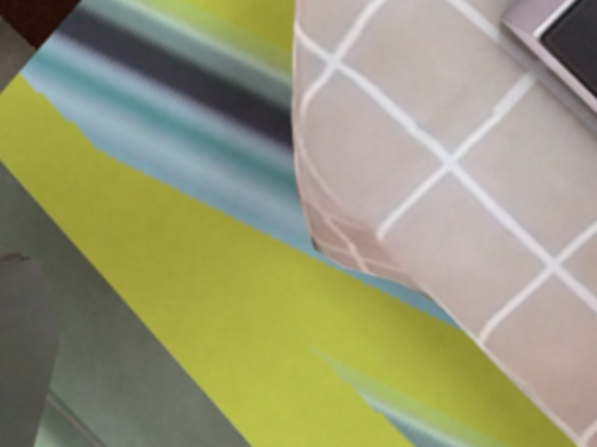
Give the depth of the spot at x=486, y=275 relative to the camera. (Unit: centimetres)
31.7 cm, roughly.
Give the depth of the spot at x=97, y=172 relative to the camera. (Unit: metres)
0.560 m or so.
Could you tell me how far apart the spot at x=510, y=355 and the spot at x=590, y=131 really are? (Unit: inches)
That's roughly 2.9 in.
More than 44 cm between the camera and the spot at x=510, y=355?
no
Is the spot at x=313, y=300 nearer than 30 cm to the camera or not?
no
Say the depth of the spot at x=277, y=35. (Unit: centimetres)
Depth: 52.2 cm.
